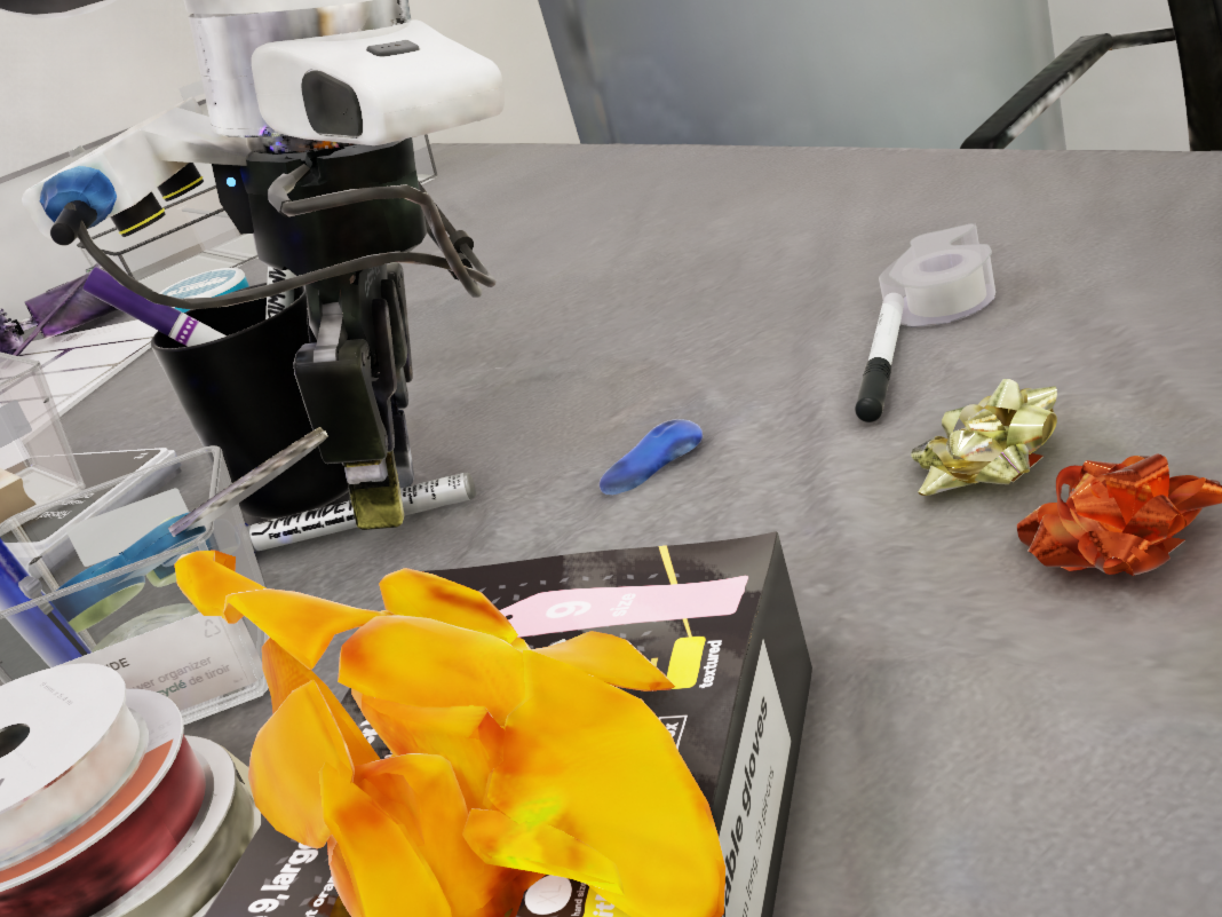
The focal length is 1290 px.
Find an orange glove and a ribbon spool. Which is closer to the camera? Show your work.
Orange glove: pixel (442, 832), depth ≈ 29.4 cm
Ribbon spool: pixel (100, 883), depth ≈ 39.6 cm
Comparison: 29.4 < 39.6
Closer to the camera: orange glove
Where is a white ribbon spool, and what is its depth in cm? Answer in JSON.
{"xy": [45, 782], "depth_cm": 38.8}
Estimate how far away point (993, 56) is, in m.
2.29
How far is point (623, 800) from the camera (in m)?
0.30
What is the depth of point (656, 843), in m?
0.29
